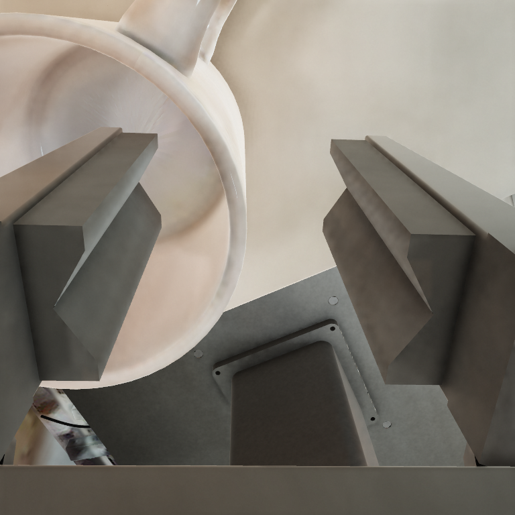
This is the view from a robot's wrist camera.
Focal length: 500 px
Aiming the tool tip at pixel 144,294 without moving forward requires 3.1 centimeters to the left and 4.4 centimeters down.
The Euclidean distance from the gripper fingertips to pixel 183,174 is 8.6 centimeters.
Aiming the tool tip at pixel 151,312 without moving forward requires 2.7 centimeters to the left and 4.2 centimeters down.
Ignoring sideways offset, pixel 144,294 is ahead of the fingertips along the tool axis by 3.1 centimeters.
The camera sees pixel 151,312 at a depth of 14.3 centimeters.
